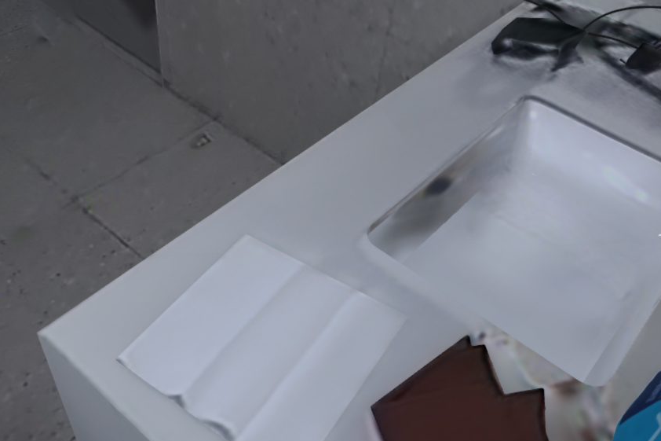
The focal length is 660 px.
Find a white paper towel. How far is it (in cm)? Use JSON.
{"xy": [223, 344], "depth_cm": 67.3}
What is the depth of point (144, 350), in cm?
66.0
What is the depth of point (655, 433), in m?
0.589
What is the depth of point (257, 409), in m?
0.626
